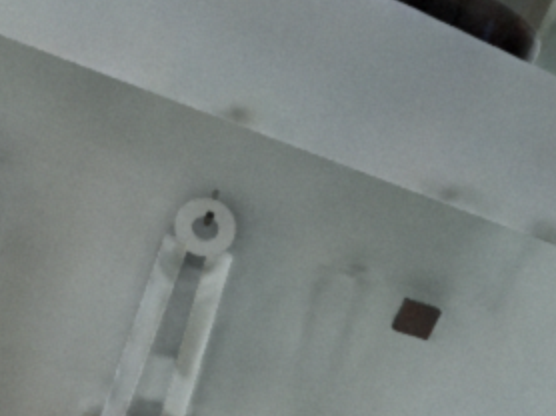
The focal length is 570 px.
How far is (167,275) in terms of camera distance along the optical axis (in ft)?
0.781

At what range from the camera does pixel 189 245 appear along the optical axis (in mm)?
235

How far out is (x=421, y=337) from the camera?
0.892 feet

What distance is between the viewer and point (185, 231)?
23.3 centimetres

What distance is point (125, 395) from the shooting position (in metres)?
0.256

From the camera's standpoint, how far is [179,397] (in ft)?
0.843

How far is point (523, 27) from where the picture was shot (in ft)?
0.483
